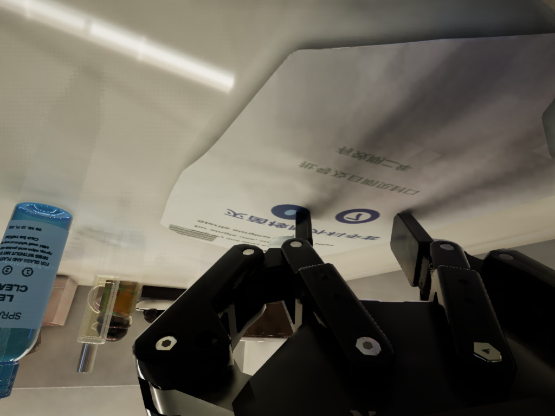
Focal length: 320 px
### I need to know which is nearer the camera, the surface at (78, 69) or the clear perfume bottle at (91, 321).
the surface at (78, 69)

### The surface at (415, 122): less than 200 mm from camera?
yes

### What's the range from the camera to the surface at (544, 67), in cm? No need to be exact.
about 7 cm

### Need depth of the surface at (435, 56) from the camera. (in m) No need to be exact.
about 0.07 m

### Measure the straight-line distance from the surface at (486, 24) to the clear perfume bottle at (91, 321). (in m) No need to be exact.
about 0.48 m

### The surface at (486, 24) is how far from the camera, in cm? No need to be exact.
about 8 cm

